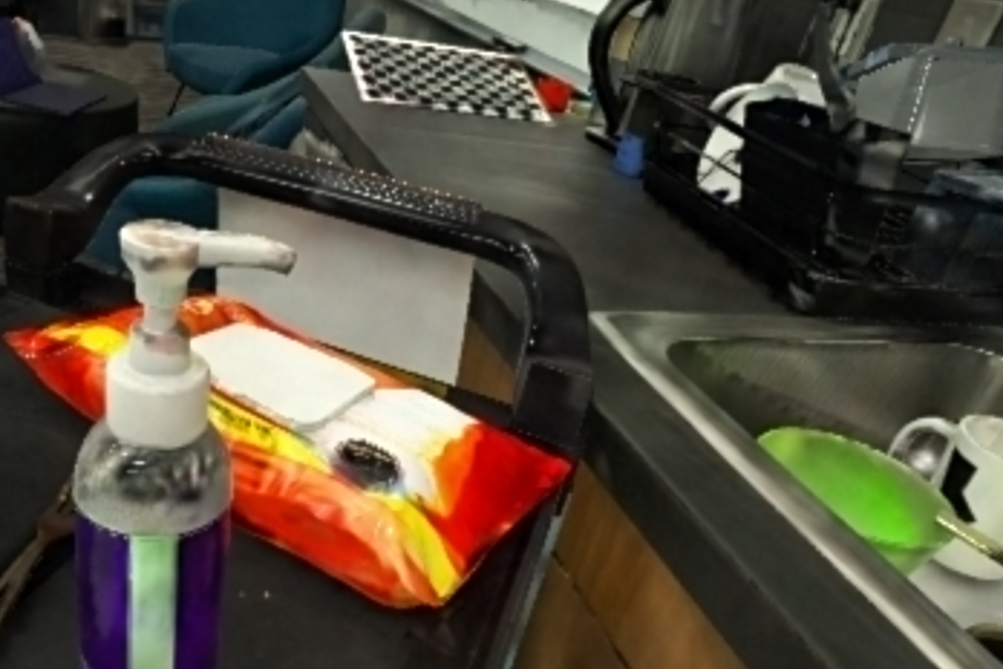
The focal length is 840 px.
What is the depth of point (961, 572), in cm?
67.2
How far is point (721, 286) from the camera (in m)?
0.774
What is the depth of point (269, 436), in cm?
44.1
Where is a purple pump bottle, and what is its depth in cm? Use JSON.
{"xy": [157, 546], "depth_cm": 23.3}
